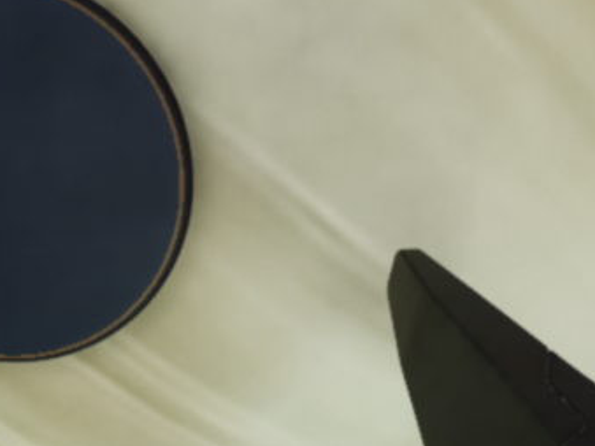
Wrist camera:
Which of the point at (x=141, y=174) or the point at (x=81, y=413) is the shorter distance from the camera? Reply in plain English.
It looks like the point at (x=141, y=174) is nearer.
Give the depth of the point at (x=43, y=364) relative to the camera. Reply in plain English.
I'd say 17.0 cm.
How far off is the point at (x=478, y=129) from whoever took this picture? Reply in plain English.
The camera is 16.8 cm from the point at (x=478, y=129).
How far does the point at (x=146, y=367) lie from the point of view of this shot? Reply in plain English.
About 17.6 cm.
What's the z-distance of the point at (x=483, y=218) from the camera? Reply in plain English.
Close to 17.8 cm.
How far is the point at (x=483, y=218) to the point at (x=141, y=174)? Reply in plain English.
Straight line: 10.0 cm.
Is the point at (x=534, y=160) less than 29 cm out from the lens? Return a boolean.
true
